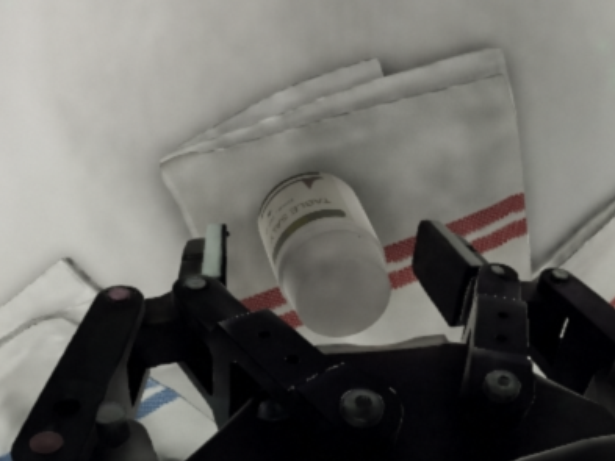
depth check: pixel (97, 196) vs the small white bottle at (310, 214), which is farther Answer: pixel (97, 196)
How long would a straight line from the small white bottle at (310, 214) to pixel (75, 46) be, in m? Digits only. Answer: 0.115
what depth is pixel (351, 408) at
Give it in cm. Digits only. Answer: 7.1
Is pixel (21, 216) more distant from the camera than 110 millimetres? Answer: yes
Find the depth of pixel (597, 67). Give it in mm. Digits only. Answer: 212
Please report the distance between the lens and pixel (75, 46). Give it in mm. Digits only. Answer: 166
